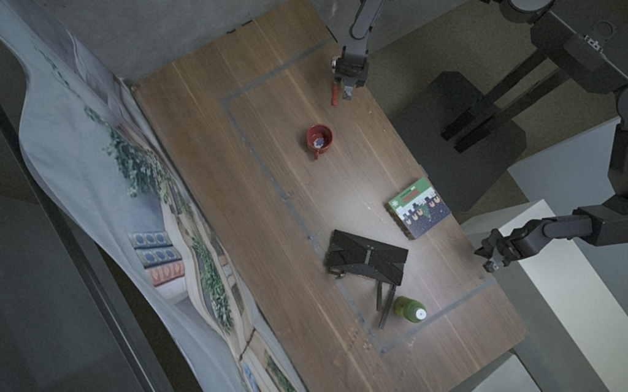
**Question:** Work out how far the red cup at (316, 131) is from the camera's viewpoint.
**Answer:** Roughly 1.41 m.

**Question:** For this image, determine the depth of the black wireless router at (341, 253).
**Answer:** Roughly 1.34 m.

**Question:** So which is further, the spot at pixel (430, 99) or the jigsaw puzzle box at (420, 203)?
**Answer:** The spot at pixel (430, 99).

